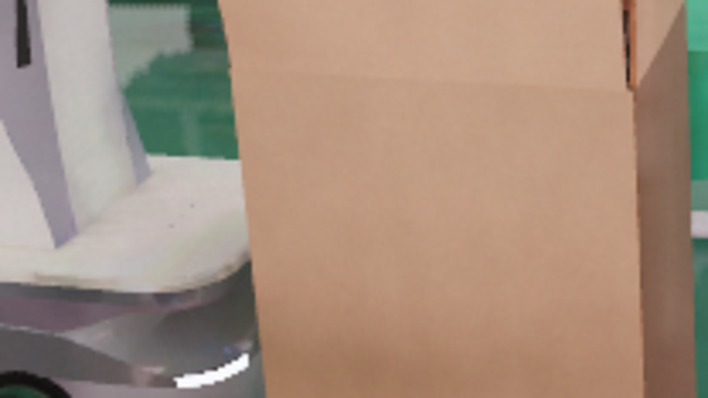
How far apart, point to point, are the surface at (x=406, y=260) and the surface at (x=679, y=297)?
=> Around 32cm.
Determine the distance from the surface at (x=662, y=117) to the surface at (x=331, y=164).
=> Around 32cm.
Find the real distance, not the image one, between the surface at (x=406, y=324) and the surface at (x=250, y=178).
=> Around 21cm.
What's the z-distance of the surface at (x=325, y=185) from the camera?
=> Around 210cm.
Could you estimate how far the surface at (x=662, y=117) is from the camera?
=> Around 209cm.
